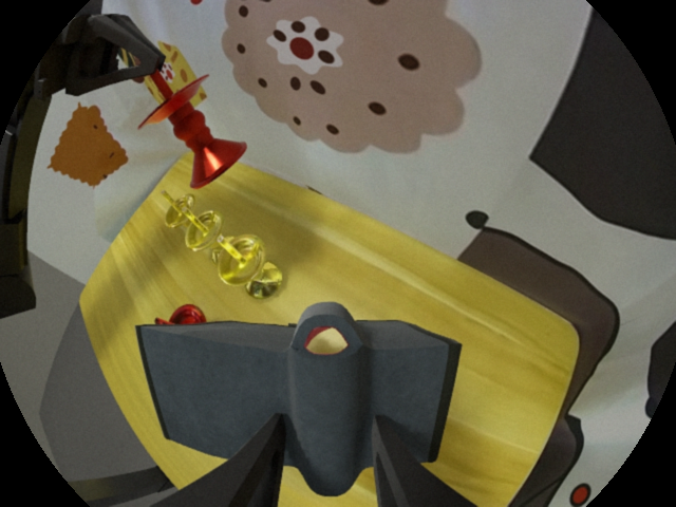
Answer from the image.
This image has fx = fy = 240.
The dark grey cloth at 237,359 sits 3.1in from the camera.
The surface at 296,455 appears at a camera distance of 3.2in.
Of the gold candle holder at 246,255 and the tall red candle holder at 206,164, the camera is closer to the tall red candle holder.
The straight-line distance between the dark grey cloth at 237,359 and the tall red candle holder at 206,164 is 6.3in.
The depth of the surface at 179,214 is 14.2in.
